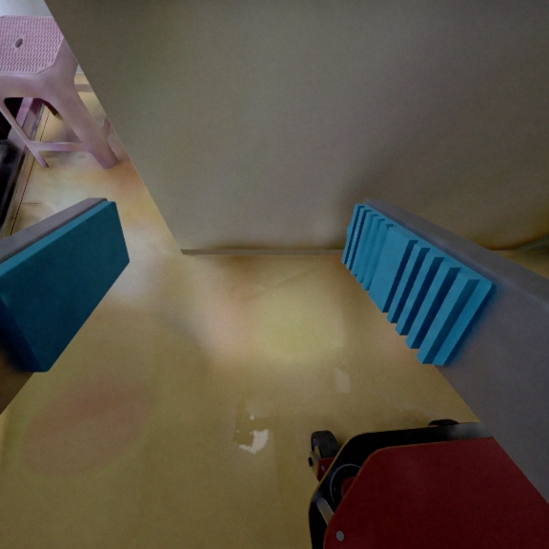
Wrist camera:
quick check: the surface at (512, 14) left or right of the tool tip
Right.

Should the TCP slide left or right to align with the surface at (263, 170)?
Right.

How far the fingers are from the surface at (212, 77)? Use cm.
Roughly 34.0 cm.

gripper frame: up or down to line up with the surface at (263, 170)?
Down.

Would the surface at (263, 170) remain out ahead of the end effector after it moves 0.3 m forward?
Yes.

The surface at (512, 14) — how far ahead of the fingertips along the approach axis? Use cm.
Roughly 28.0 cm.

